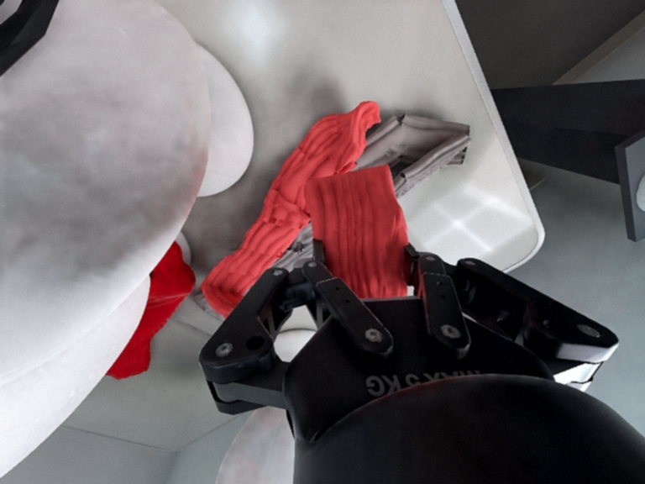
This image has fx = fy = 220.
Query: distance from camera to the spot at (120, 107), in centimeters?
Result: Approximately 8.5 centimeters.
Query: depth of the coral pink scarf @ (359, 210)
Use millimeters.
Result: Approximately 152 millimeters.
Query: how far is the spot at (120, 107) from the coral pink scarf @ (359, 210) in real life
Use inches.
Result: Approximately 4.9 inches.
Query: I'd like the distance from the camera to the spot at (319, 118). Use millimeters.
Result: Approximately 260 millimeters.
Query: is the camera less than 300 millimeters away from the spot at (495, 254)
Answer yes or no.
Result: No.
